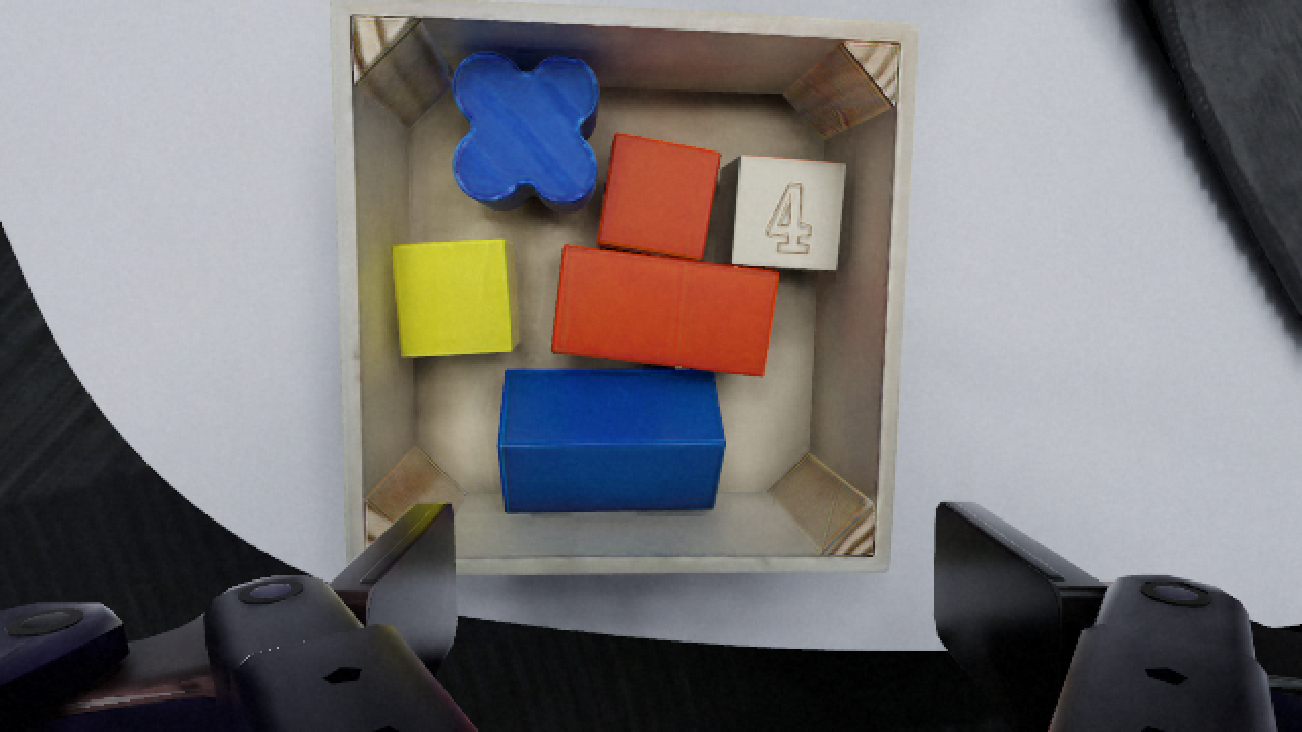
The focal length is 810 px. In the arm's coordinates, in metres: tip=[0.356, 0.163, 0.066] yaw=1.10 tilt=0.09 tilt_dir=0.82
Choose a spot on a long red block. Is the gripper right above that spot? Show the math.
Long red block: pixel (672, 299)
Spot straight below the gripper: (652, 448)
Gap right in the picture ≈ 0.007 m
Gap up in the picture ≈ 0.037 m
Picture right, in the arm's axes = (cos(yaw), sin(yaw)) = (cos(1.10), sin(1.10)) = (0.454, 0.891)
Picture up, in the arm's axes = (-sin(yaw), cos(yaw)) = (-0.891, 0.454)
Move = gap right · picture right + gap up · picture up = 0.007 · (0.454, 0.891) + 0.037 · (-0.891, 0.454) = (-0.030, 0.023) m
Goal = tip + move = (0.356, 0.163) + (-0.030, 0.023) = (0.326, 0.186) m
Length of the move = √((-0.030)² + 0.023²) = 0.038 m
Lined up (within 0.02 m)? 0.038 ≥ 0.02, so no
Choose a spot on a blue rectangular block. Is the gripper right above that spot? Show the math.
Blue rectangular block: pixel (552, 446)
Spot straight below the gripper: (652, 448)
Gap right in the picture ≈ -0.025 m
Gap up in the picture ≈ 0.001 m
Picture right, in the arm's axes = (cos(yaw), sin(yaw)) = (cos(1.10), sin(1.10)) = (0.454, 0.891)
Picture up, in the arm's axes = (-sin(yaw), cos(yaw)) = (-0.891, 0.454)
Move = gap right · picture right + gap up · picture up = -0.025 · (0.454, 0.891) + 0.001 · (-0.891, 0.454) = (-0.012, -0.022) m
Goal = tip + move = (0.356, 0.163) + (-0.012, -0.022) = (0.344, 0.141) m
Length of the move = √((-0.012)² + (-0.022)²) = 0.025 m
Lined up (within 0.02 m)? 0.025 ≥ 0.02, so no
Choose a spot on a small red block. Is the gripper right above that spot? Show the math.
Small red block: pixel (645, 214)
Spot straight below the gripper: (652, 448)
Gap right in the picture ≈ 0.000 m
Gap up in the picture ≈ 0.060 m
Picture right, in the arm's axes = (cos(yaw), sin(yaw)) = (cos(1.10), sin(1.10)) = (0.454, 0.891)
Picture up, in the arm's axes = (-sin(yaw), cos(yaw)) = (-0.891, 0.454)
Move = gap right · picture right + gap up · picture up = 0.000 · (0.454, 0.891) + 0.060 · (-0.891, 0.454) = (-0.053, 0.027) m
Goal = tip + move = (0.356, 0.163) + (-0.053, 0.027) = (0.303, 0.190) m
Length of the move = √((-0.053)² + 0.027²) = 0.059 m
Lined up (within 0.02 m)? 0.059 ≥ 0.02, so no
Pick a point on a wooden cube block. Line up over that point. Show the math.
Wooden cube block: pixel (798, 226)
Spot straight below the gripper: (652, 448)
Gap right in the picture ≈ 0.041 m
Gap up in the picture ≈ 0.057 m
Picture right, in the arm's axes = (cos(yaw), sin(yaw)) = (cos(1.10), sin(1.10)) = (0.454, 0.891)
Picture up, in the arm's axes = (-sin(yaw), cos(yaw)) = (-0.891, 0.454)
Move = gap right · picture right + gap up · picture up = 0.041 · (0.454, 0.891) + 0.057 · (-0.891, 0.454) = (-0.032, 0.062) m
Goal = tip + move = (0.356, 0.163) + (-0.032, 0.062) = (0.324, 0.225) m
Length of the move = √((-0.032)² + 0.062²) = 0.070 m
Already lined up (within 0.02 m)? 0.070 ≥ 0.02, so no
